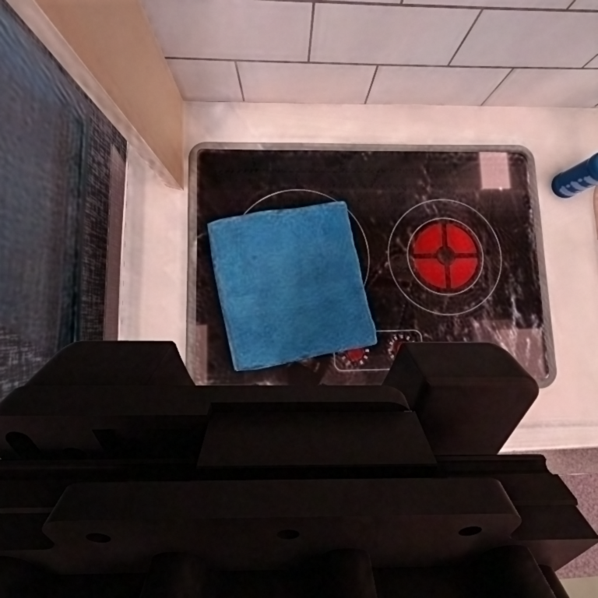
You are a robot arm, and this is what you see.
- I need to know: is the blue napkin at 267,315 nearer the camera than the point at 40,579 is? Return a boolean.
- false
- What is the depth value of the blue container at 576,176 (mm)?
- roughly 213 mm
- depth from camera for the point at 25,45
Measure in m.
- roughly 0.22 m
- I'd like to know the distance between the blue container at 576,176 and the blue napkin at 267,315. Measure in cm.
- roughly 25 cm
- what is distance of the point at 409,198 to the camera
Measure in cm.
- roughly 22 cm
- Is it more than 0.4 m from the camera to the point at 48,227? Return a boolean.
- false
